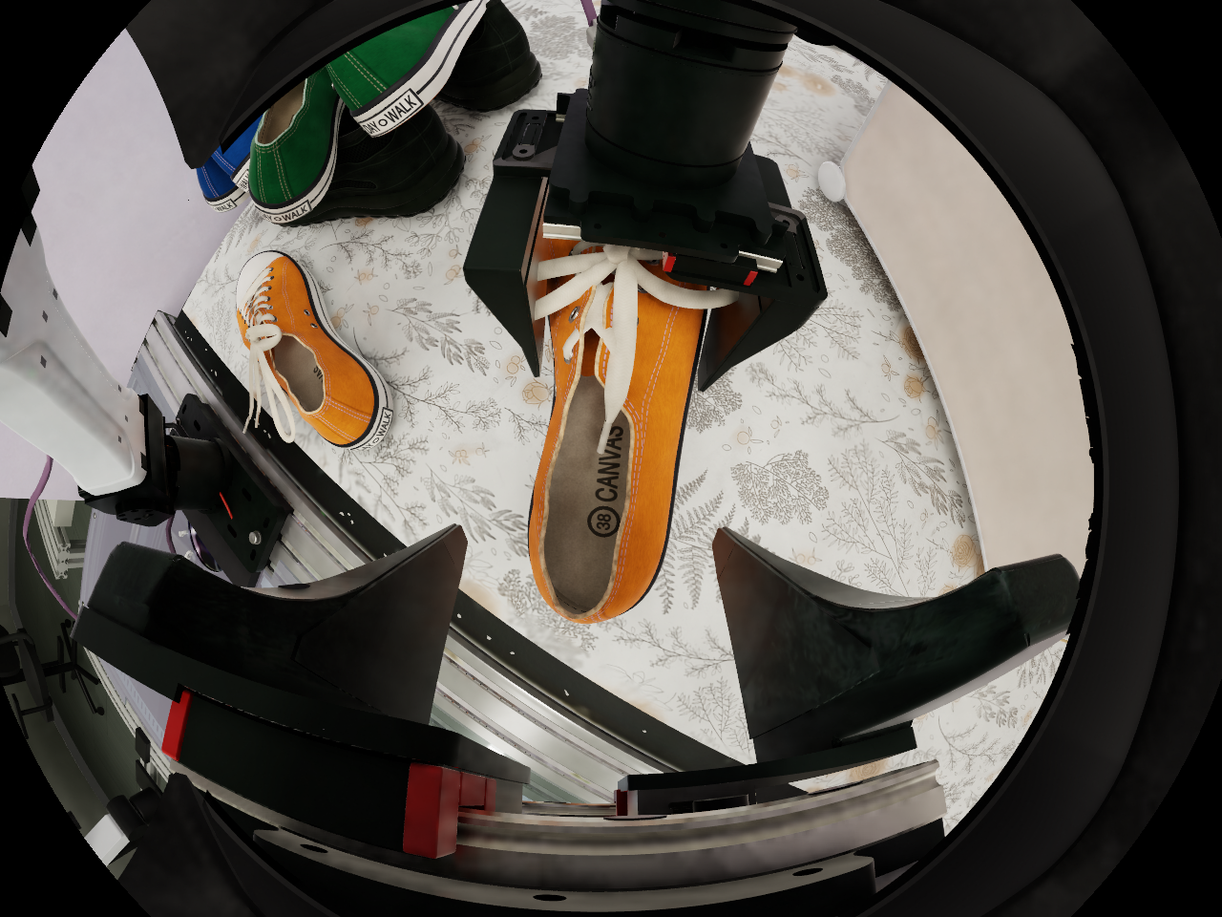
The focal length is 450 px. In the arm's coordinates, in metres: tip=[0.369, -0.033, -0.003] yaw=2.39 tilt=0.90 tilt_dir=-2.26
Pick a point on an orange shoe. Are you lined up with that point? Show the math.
Orange shoe: pixel (598, 510)
Where the gripper would land, going straight down: (599, 512)
Offset right in the picture ≈ -0.001 m
Offset up in the picture ≈ 0.001 m
Picture right, in the arm's axes = (cos(yaw), sin(yaw)) = (cos(2.39), sin(2.39)) = (-0.731, 0.683)
Picture up, in the arm's axes = (-sin(yaw), cos(yaw)) = (-0.683, -0.731)
Move = offset right × picture right + offset up × picture up = -0.001 × (-0.731, 0.683) + 0.001 × (-0.683, -0.731) = (0.000, -0.001) m
Goal = tip + move = (0.369, -0.033) + (0.000, -0.001) = (0.369, -0.034) m
Length of the move = √(0.000² + (-0.001)²) = 0.001 m
Lined up (within 0.02 m)? 0.001 < 0.02, so yes
